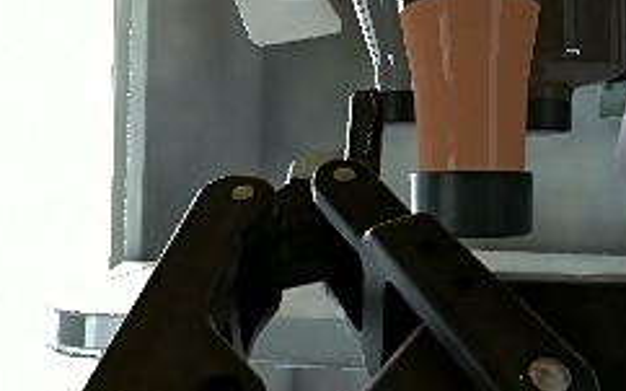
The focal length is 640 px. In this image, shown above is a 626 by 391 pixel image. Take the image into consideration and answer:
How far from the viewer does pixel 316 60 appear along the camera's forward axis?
392 millimetres

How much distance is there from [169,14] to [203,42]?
0.030 metres

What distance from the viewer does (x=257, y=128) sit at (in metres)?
0.392

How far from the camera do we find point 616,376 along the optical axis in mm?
83

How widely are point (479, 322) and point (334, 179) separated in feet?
0.148

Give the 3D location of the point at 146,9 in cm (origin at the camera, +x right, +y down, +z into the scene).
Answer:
(-7.5, -8.5, 29.1)

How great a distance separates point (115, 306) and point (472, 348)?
0.149 m

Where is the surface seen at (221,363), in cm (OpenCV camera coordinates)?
(-1.2, 2.1, 8.6)

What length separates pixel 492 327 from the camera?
0.083 meters

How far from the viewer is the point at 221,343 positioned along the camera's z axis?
0.089 metres

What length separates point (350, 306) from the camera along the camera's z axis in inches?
4.86

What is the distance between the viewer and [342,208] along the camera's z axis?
113 mm

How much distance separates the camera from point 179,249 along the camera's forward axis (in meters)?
0.105

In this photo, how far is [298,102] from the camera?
397 millimetres

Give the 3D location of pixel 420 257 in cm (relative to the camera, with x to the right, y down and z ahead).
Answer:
(1.6, 0.9, 9.5)
